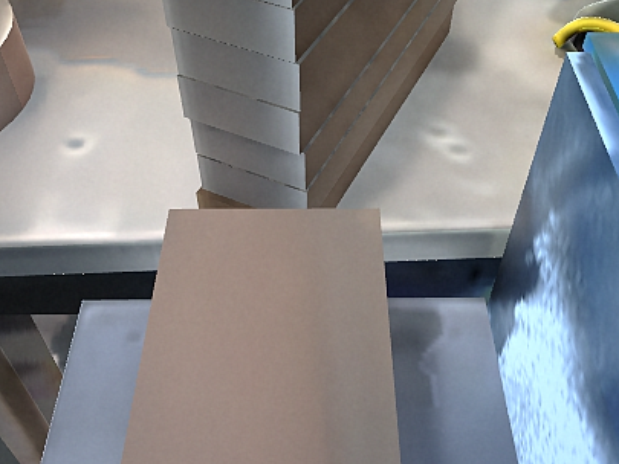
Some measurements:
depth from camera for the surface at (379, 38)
About 0.272 m

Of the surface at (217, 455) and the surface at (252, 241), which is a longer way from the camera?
The surface at (252, 241)

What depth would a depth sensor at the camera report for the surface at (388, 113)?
About 0.318 m

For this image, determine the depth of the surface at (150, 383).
About 0.123 m

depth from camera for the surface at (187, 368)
About 0.125 m

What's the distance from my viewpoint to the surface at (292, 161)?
About 0.240 m

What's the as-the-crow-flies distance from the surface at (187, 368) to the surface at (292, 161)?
About 0.126 m

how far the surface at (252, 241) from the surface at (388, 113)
About 0.188 m

